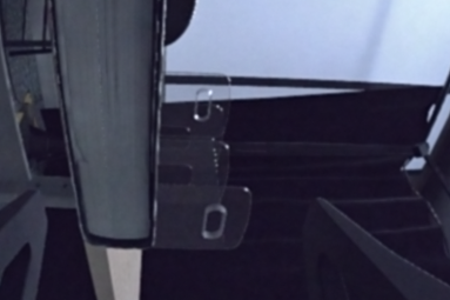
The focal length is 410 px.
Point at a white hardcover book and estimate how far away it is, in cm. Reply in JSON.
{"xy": [121, 52], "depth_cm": 14.8}
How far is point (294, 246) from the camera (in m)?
1.774
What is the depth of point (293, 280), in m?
1.636
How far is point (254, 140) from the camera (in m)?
2.048
